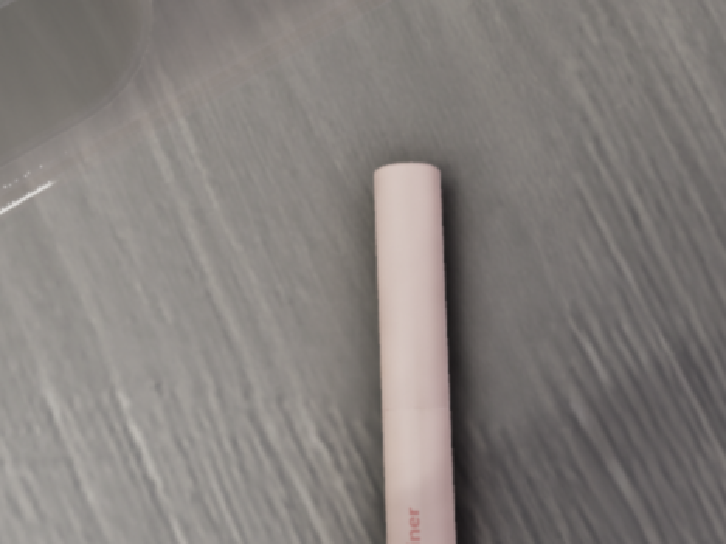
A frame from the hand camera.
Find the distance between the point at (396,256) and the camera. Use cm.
16.8cm
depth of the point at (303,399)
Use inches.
6.9in
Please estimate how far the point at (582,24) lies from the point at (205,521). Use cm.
12.0cm
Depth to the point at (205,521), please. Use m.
0.172m
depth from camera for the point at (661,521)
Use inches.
6.7in
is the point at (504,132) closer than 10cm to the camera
no
